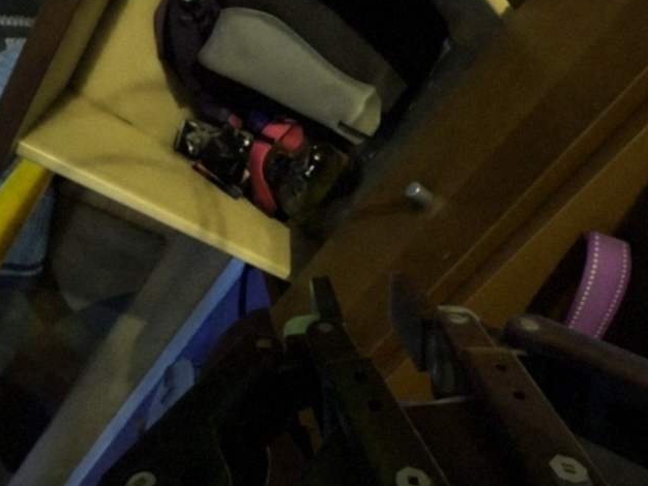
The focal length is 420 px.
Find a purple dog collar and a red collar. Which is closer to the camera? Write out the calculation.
Purple dog collar: at (612, 271), depth ≈ 23.8 cm
Red collar: at (292, 139), depth ≈ 44.2 cm
Comparison: 23.8 < 44.2
Answer: purple dog collar
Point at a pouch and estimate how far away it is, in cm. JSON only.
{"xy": [328, 25], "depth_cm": 38.8}
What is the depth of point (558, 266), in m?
0.26
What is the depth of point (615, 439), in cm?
10.3
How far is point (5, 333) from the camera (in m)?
1.46
